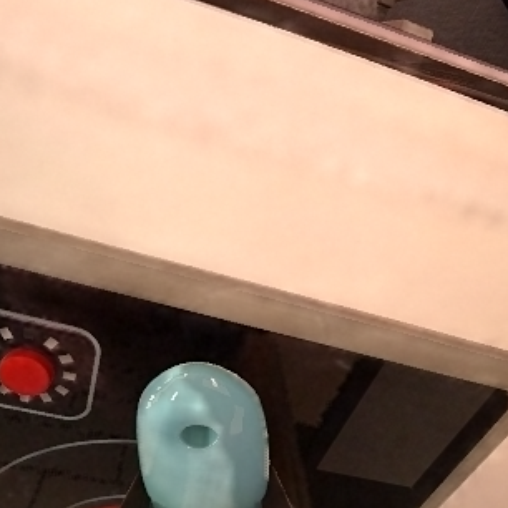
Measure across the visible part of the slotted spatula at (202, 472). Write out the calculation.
Actual span ≈ 1.9 cm
Edge pixels: (141, 472), (268, 472)
Span in pixels = 268 - 141 = 127 px
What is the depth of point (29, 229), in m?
0.08
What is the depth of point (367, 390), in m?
0.10
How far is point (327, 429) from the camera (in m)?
0.10
